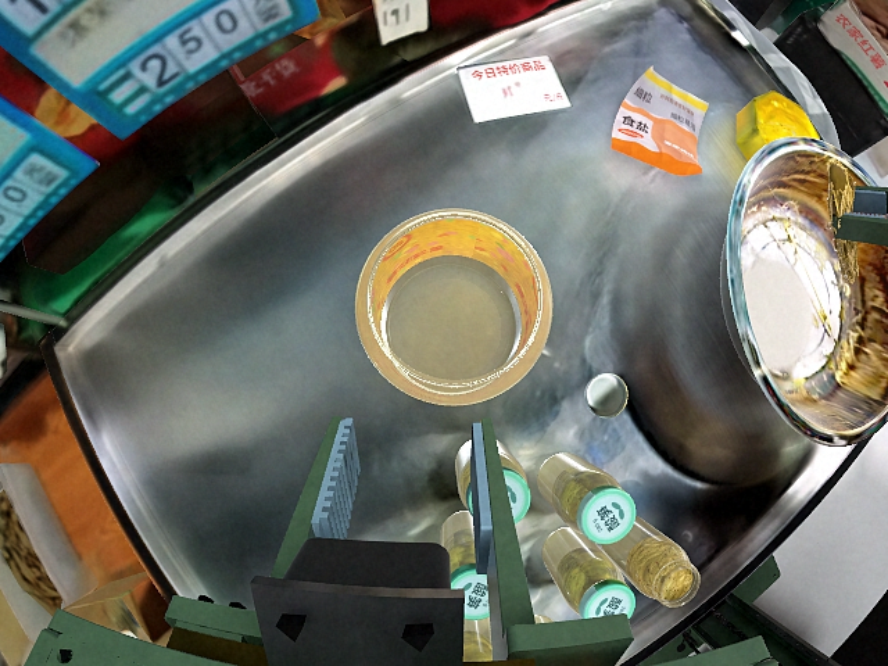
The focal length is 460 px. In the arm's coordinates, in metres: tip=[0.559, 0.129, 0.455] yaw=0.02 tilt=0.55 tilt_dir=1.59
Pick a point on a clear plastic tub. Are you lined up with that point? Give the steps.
Clear plastic tub: pixel (451, 326)
Where the gripper would land: (434, 395)
Offset right in the picture: about 0.019 m
Offset up in the picture: about 0.078 m
Picture right, in the arm's axes = (cos(yaw), sin(yaw)) = (cos(0.02), sin(0.02)) = (1.000, 0.020)
Picture up, in the arm's axes = (-sin(yaw), cos(yaw)) = (-0.020, 1.000)
Move = offset right * picture right + offset up * picture up = 0.019 * (1.000, 0.020) + 0.078 * (-0.020, 1.000) = (0.017, 0.078) m
New position = tip + move = (0.559, 0.129) + (0.017, 0.078) = (0.576, 0.207) m
Length of the move = sqrt(0.017^2 + 0.078^2) = 0.080 m
Lined up (within 0.02 m)? 0.080 >= 0.02, so no
